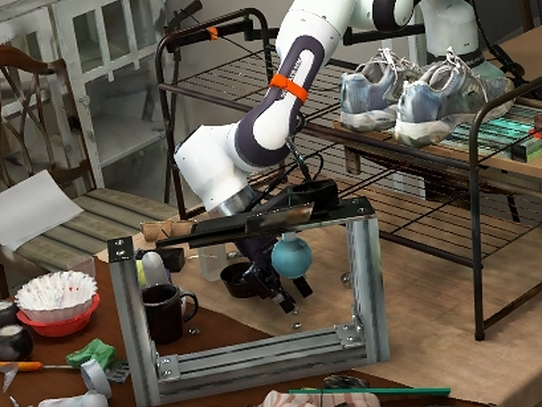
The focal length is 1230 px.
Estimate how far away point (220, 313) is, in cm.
224.4
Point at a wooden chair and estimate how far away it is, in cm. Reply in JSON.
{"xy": [85, 230], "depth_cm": 345.3}
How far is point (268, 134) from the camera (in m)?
2.072
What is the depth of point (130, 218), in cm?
350.3
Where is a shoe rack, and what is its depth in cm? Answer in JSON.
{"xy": [353, 138], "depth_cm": 209.6}
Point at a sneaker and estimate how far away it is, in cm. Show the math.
Pixel: (457, 89)
Edges: (393, 136), (475, 74)
Size in the image = √((475 - 393)² + (136 - 74)²) = 103 px
Actual size ≈ 18.1 cm
Depth = focal length · actual size / size in the image = 1230 · 18.1 / 103 = 216.1 cm
